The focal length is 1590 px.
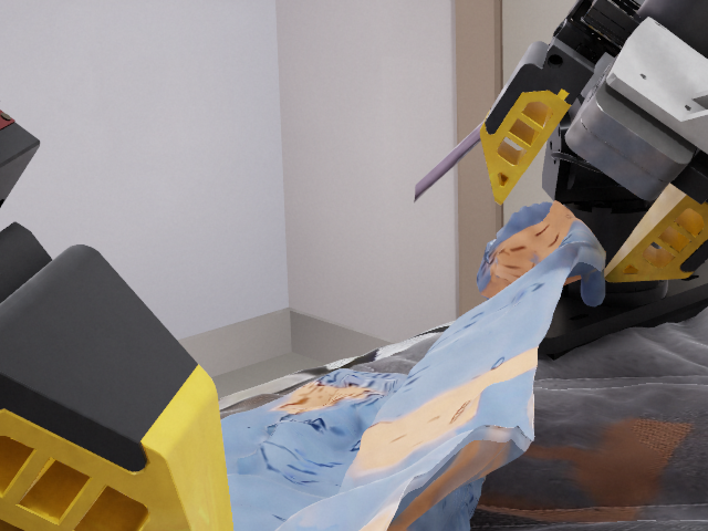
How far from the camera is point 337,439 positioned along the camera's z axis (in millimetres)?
802

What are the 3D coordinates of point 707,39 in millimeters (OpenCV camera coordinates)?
(138, -89, 623)

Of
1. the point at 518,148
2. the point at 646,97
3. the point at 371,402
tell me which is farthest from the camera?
the point at 518,148

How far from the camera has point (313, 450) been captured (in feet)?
2.552

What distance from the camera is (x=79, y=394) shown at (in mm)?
263

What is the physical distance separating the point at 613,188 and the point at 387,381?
21.6 cm

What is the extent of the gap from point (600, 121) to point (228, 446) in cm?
30.4

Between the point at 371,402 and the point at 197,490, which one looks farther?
the point at 371,402

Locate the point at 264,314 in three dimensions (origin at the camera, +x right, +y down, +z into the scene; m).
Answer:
(-0.141, 0.078, 2.533)

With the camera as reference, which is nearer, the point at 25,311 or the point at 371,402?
the point at 25,311

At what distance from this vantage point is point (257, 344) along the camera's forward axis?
251.7 centimetres

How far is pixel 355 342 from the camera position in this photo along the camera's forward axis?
96.23 inches

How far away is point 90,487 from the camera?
267mm

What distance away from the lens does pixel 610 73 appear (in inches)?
22.56

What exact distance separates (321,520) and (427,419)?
128 mm

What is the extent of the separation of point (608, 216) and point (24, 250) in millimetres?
694

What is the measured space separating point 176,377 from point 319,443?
50.4 centimetres

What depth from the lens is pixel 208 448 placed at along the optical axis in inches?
11.31

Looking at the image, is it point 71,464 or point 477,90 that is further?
point 477,90

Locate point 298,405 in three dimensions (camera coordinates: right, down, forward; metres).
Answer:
(-0.029, 0.073, 0.835)

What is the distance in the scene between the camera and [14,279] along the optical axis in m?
0.292

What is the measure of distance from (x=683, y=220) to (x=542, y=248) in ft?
0.242

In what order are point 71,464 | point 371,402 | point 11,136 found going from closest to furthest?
point 71,464, point 11,136, point 371,402
